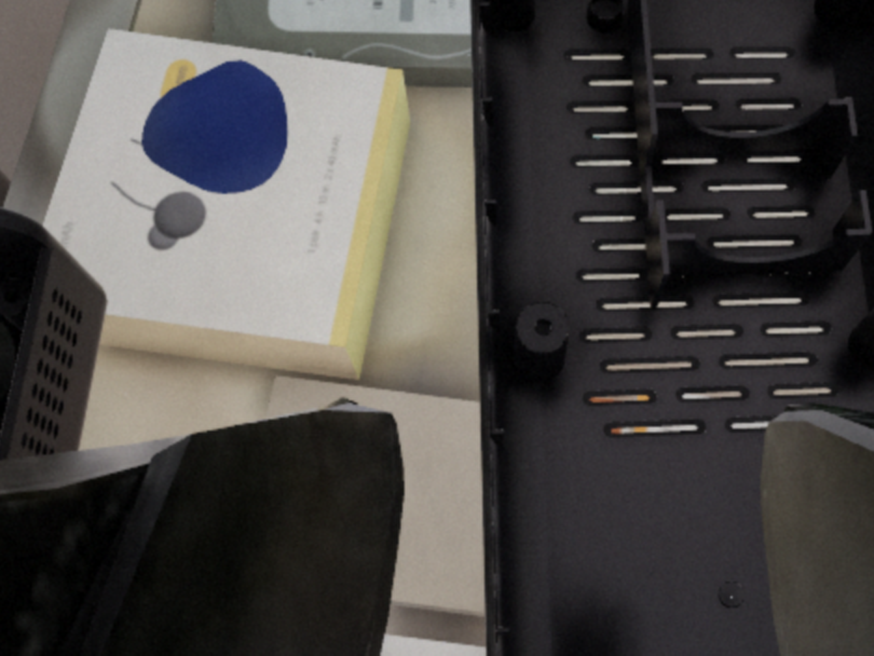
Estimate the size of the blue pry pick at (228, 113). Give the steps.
Physical size ≈ 2.7 cm
Endpoints: (189, 184), (255, 66)
Size in the image = √((255 − 189)² + (184 − 66)²) = 135 px
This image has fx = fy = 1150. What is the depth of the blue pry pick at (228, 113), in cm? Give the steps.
Depth = focal length × physical size ÷ size in the image = 1150 × 2.7 ÷ 135 = 23.0 cm
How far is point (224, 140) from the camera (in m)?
0.221
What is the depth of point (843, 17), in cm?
23.6
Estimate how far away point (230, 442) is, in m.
0.062
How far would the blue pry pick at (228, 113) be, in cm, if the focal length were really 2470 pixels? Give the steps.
Depth = focal length × physical size ÷ size in the image = 2470 × 2.7 ÷ 135 = 49.4 cm
